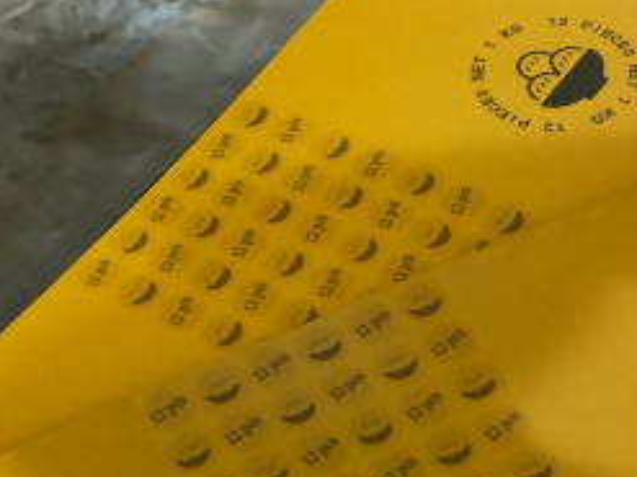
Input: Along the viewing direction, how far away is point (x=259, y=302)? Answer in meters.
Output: 1.28
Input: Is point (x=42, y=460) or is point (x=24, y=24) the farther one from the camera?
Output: point (x=24, y=24)
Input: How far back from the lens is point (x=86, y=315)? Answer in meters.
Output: 1.29
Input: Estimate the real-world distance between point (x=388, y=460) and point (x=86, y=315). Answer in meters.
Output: 0.20
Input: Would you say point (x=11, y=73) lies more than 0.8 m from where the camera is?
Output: yes
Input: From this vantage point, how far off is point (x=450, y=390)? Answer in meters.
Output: 1.21
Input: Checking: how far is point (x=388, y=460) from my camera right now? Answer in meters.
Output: 1.19
